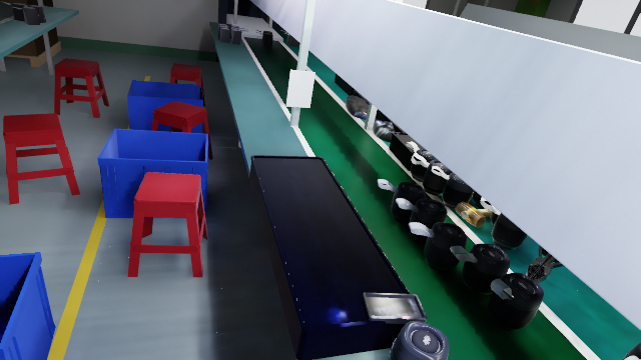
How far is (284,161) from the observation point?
1.630 m

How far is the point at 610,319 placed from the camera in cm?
123.2

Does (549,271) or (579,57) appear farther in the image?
(549,271)

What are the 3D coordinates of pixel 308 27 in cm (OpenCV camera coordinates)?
(-6.0, -79.5, 204.1)

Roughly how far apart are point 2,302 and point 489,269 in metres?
1.851

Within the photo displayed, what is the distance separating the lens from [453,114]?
3.633 feet

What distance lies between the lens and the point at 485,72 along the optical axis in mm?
1051

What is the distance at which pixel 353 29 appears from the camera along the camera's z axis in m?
1.862

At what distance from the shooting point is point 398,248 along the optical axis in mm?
1390

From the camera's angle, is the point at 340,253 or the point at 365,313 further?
the point at 340,253

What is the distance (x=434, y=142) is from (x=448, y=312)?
500 mm

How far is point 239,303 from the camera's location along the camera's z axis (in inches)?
79.68

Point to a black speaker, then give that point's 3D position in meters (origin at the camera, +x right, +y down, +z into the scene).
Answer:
(440,261), at (0.389, 0.265, 1.275)

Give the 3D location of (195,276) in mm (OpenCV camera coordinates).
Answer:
(-678, 526, 2132)

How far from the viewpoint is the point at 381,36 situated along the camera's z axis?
1.606 m

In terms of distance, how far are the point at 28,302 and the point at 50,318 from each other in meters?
0.295

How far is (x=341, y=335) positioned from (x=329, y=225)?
411 millimetres
